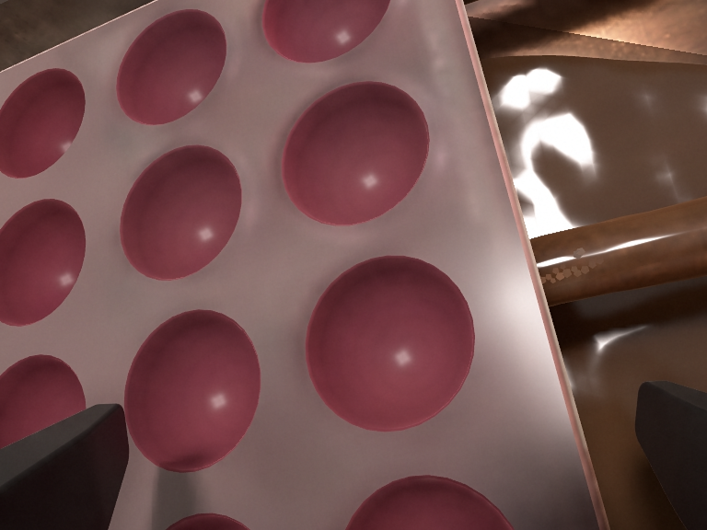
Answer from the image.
Q1. how far away is the spot at pixel (558, 426) from the camera in this shot
(Unit: meters) Format: JSON
A1. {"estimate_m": 0.096}

Q2. how far apart the spot at pixel (79, 357) and the spot at pixel (8, 505)
(Unit: meters) Format: JSON
A2. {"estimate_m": 0.065}

Q3. i need the depth for the spot at pixel (82, 156)
(Unit: meters) Format: JSON
A3. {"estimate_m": 0.150}

Q4. Give the depth of the spot at pixel (79, 357) relative to the camera. (Unit: meters) Format: JSON
A4. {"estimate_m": 0.133}

